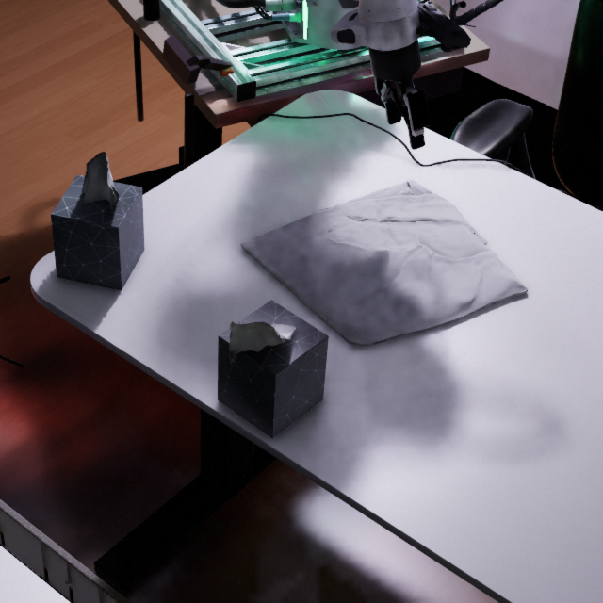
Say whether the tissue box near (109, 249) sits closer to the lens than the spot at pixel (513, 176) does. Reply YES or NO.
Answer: YES
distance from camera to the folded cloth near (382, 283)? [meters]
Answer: 2.06
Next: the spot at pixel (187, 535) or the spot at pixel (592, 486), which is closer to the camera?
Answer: spot at pixel (592, 486)
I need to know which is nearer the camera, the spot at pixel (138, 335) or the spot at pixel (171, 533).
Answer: spot at pixel (138, 335)
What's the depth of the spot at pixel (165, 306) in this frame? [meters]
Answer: 2.02
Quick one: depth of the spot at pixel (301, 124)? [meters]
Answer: 2.41
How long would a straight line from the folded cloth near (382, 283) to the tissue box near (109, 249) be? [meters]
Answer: 0.42
